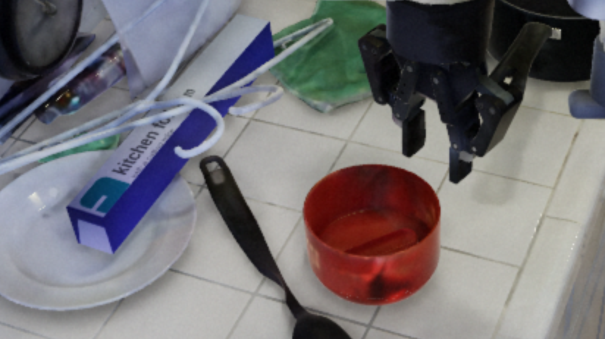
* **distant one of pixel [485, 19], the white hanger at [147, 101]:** white hanger at [147, 101]
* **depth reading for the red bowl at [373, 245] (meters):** 1.058
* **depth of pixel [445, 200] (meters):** 1.129
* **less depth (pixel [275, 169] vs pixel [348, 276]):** pixel [348, 276]
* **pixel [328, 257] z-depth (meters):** 1.002
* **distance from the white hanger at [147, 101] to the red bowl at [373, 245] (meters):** 0.274
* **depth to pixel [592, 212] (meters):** 1.112
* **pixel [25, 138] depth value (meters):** 1.246
